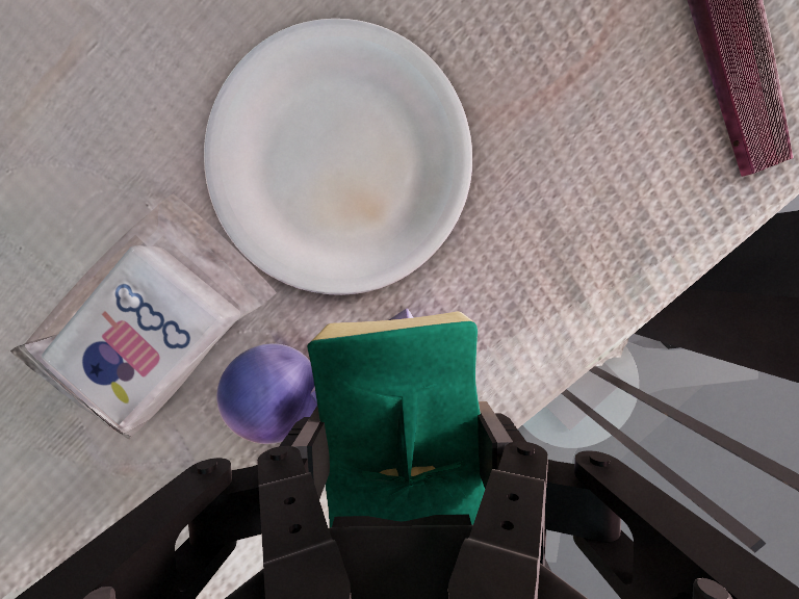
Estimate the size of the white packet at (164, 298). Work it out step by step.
Physical span ≈ 14.5 cm
Opposite edges: (66, 397), (224, 239)
Span in pixels = √((224 - 66)² + (397 - 239)²) = 223 px
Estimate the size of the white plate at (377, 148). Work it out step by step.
Physical span ≈ 17.6 cm
Opposite edges: (241, 252), (433, 60)
Span in pixels = √((433 - 241)² + (252 - 60)²) = 272 px
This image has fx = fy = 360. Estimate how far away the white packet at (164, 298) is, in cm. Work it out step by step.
Distance from the camera = focal length × physical span / span in pixels = 360 × 14.5 / 223 = 23.4 cm
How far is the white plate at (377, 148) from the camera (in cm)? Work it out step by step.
Distance from the camera = focal length × physical span / span in pixels = 360 × 17.6 / 272 = 23.3 cm
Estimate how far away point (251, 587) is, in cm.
6.4
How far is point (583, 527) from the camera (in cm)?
9.6
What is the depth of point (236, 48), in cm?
23.9
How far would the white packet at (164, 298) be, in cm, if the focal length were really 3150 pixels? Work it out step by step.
Distance from the camera = focal length × physical span / span in pixels = 3150 × 14.5 / 223 = 204.8 cm
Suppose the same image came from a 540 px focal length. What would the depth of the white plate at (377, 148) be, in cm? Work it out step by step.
Distance from the camera = focal length × physical span / span in pixels = 540 × 17.6 / 272 = 34.9 cm
